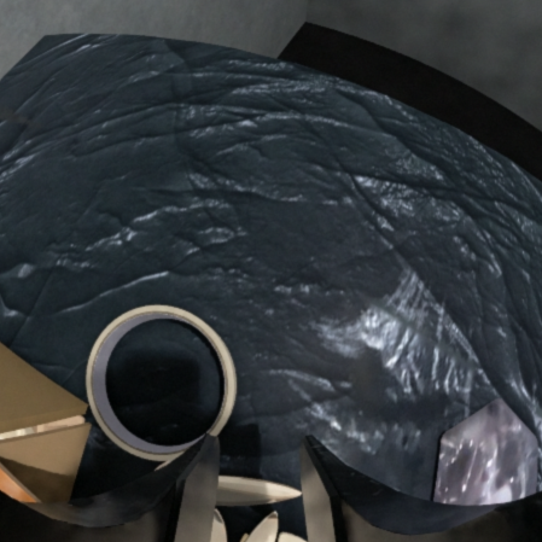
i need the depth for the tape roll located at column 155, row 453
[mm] 164 mm
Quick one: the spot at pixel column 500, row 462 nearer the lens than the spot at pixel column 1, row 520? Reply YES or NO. NO
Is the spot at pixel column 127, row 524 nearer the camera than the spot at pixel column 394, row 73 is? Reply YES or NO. YES
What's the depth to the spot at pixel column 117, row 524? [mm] 36 mm
